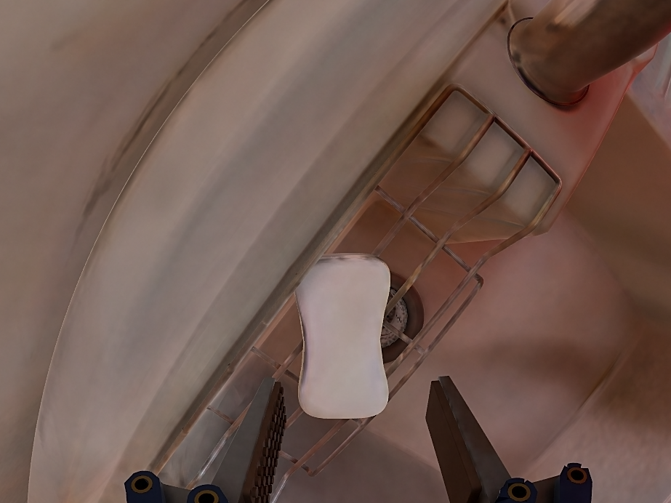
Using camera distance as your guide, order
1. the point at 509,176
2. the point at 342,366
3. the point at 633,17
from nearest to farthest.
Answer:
the point at 633,17 < the point at 509,176 < the point at 342,366

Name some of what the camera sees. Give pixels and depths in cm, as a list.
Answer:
- white bar soap [341,328]: 16.3 cm
- wire rack [347,214]: 14.4 cm

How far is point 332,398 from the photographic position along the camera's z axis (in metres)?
0.164

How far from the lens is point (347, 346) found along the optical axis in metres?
0.163

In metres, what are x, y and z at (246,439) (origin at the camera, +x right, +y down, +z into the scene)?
(-0.027, 0.056, 0.087)

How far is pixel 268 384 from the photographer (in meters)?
0.115

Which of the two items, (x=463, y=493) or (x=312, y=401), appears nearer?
(x=463, y=493)

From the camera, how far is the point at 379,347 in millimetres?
167

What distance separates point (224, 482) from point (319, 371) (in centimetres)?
9.6

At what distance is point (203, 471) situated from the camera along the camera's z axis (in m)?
0.167

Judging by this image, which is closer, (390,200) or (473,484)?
(473,484)

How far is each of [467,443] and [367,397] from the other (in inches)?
3.41

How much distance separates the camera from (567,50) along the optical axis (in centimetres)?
10.2

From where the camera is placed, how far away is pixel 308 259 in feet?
0.484

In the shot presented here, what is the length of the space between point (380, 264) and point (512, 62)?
4.97 inches

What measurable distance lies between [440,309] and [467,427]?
9.2cm

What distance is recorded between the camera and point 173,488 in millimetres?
65

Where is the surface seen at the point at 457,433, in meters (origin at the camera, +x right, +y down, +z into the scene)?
(0.037, 0.056, 0.088)
